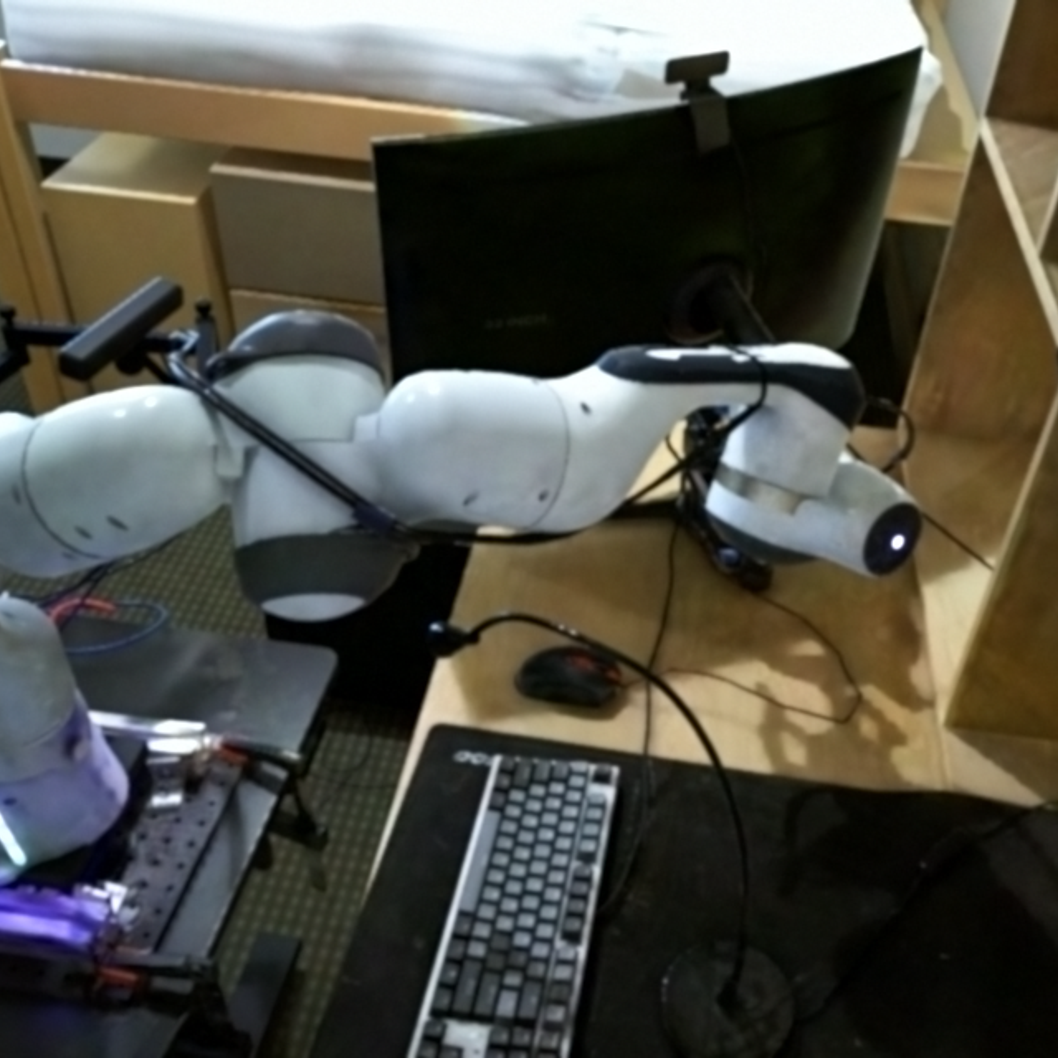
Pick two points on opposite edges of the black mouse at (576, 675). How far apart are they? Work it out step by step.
Actual size: about 11.5 cm
Edge pixels: (519, 668), (619, 681)
Size in the image = sqrt((619 - 519)^2 + (681 - 668)^2) = 101 px
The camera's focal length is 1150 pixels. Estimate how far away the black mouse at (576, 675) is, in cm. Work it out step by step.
Distance from the camera = focal length * actual size / size in the image = 1150 * 11.5 / 101 = 130.9 cm
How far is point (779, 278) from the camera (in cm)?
141.4
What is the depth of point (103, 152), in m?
2.496
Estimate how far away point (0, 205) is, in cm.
237.7
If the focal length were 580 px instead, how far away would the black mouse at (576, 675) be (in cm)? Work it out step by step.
Distance from the camera = focal length * actual size / size in the image = 580 * 11.5 / 101 = 66.0 cm
